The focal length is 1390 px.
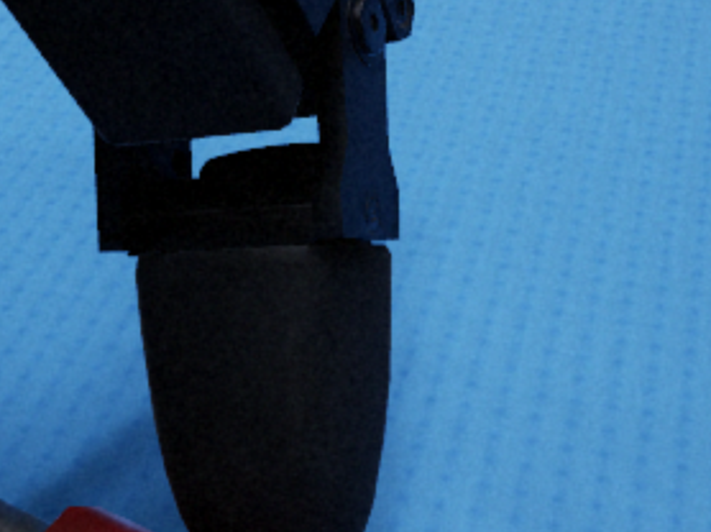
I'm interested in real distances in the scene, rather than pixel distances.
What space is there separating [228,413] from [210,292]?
1.1cm

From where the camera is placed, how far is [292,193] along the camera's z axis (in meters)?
0.13

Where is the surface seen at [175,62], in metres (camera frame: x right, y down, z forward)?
(-0.015, -0.017, 0.115)

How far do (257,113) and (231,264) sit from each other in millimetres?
14

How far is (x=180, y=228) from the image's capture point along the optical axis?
0.423 feet

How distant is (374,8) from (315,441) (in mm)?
40

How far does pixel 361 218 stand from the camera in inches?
4.95

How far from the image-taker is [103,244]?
13.2 centimetres

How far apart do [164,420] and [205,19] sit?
4.0cm

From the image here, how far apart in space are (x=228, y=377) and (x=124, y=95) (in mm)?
27

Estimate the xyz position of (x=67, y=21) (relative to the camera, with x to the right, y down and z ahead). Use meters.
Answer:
(-0.024, -0.020, 0.113)

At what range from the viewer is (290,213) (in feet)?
0.41

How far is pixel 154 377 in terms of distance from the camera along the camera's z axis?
0.13 m

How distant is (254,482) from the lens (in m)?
0.13

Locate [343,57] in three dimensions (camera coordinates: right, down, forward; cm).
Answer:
(-0.1, -1.9, 12.4)

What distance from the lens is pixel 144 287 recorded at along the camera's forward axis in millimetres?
130

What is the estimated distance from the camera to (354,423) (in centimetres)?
12.8
